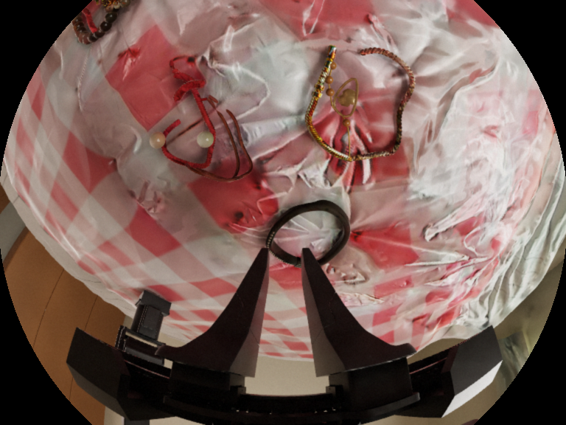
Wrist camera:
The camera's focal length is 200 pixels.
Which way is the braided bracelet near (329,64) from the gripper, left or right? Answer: right
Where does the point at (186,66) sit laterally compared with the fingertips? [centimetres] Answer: 5.7 to the left
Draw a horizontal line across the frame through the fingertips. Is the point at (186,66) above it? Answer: yes
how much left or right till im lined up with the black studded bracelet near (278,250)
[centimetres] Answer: 0.6 to the left
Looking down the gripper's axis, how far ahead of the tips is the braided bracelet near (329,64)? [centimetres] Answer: 4.0
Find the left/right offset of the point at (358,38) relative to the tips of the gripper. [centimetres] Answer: 4.0 to the right
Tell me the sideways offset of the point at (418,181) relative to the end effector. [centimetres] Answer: 11.1 to the right
